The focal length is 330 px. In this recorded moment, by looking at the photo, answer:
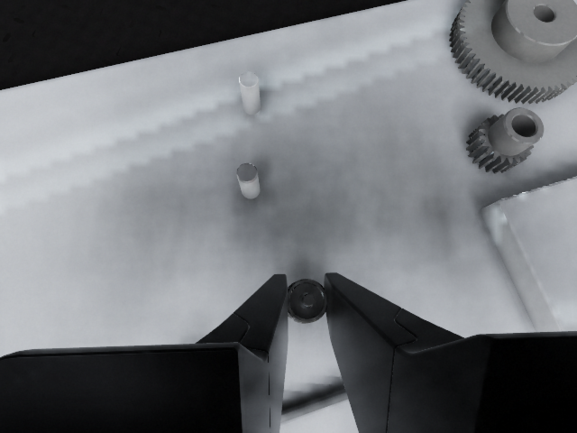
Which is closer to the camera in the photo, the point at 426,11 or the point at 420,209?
the point at 420,209

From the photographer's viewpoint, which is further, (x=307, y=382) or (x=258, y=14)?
(x=258, y=14)

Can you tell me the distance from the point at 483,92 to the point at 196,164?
136 millimetres

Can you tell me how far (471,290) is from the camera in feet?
0.430

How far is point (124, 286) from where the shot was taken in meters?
0.127

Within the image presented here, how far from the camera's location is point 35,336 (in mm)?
121

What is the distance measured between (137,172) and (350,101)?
0.098 metres

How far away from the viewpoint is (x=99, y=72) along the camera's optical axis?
0.151 metres

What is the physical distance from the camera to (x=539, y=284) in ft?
0.390

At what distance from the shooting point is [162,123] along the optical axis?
0.478ft

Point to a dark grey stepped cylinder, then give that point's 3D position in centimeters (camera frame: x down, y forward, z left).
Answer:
(307, 305), at (2.6, 9.7, -0.6)

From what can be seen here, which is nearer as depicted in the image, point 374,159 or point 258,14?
point 374,159

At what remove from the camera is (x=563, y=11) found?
14.4 centimetres

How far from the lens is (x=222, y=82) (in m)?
0.152

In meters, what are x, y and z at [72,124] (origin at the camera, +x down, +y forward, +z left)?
(-0.040, 0.144, 0.093)

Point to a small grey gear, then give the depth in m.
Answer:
(498, 136), 0.132 m

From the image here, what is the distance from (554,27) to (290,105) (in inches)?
4.57

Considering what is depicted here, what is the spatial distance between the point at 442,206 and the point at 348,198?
40 millimetres

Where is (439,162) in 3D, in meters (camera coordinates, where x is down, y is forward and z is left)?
(-0.023, 0.145, -0.066)
